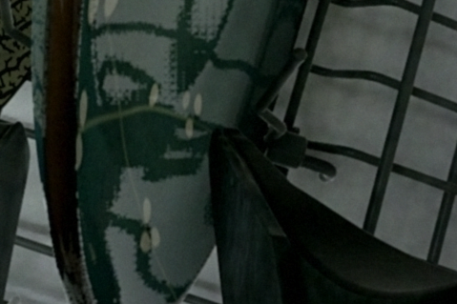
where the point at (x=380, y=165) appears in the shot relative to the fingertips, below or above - below
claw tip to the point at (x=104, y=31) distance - 1.7cm
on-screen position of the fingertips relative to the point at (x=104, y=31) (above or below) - below
